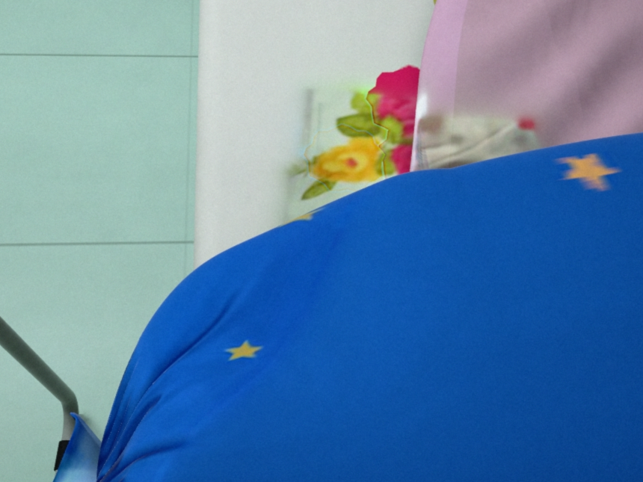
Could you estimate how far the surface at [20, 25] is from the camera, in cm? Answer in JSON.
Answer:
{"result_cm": 111.8}
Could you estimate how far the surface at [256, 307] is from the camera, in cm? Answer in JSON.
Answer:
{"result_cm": 38.8}
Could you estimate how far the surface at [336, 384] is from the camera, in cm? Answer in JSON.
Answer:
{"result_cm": 35.1}
